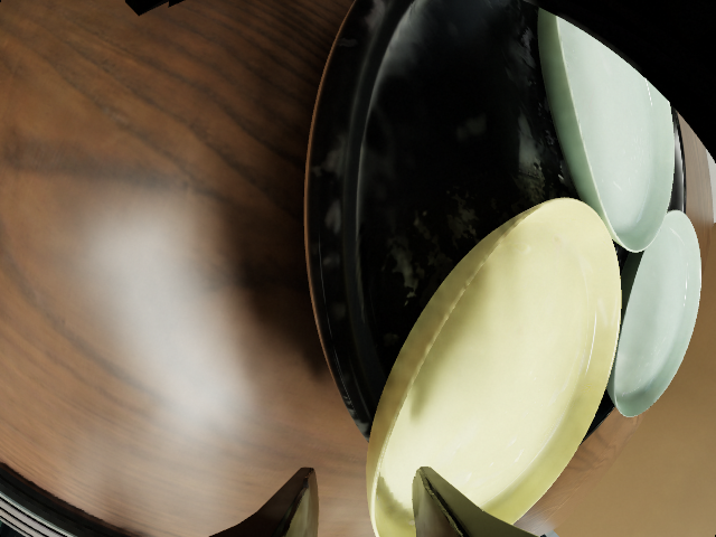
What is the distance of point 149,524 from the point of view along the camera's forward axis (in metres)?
0.100

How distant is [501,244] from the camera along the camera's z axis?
4.23 inches

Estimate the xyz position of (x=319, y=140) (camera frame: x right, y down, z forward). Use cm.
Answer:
(-0.9, -3.0, 6.8)

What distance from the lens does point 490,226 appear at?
11.5 centimetres

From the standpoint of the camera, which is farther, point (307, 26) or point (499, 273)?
point (499, 273)

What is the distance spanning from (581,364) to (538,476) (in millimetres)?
80

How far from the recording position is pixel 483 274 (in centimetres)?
10.5

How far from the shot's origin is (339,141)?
6.9 cm

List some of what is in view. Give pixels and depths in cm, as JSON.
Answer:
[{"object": "yellow plate", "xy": [516, 408], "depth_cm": 12.9}]

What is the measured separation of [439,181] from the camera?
103 mm

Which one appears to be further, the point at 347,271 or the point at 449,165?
the point at 449,165

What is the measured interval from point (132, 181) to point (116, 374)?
0.226 feet

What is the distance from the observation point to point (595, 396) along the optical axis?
152 millimetres

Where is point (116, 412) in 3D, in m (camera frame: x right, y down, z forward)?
(-0.095, 0.057, 0.086)

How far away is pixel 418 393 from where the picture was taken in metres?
0.098

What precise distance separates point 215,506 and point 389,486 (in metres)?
0.091

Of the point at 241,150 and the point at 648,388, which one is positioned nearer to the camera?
the point at 241,150

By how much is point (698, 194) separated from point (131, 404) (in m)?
0.689
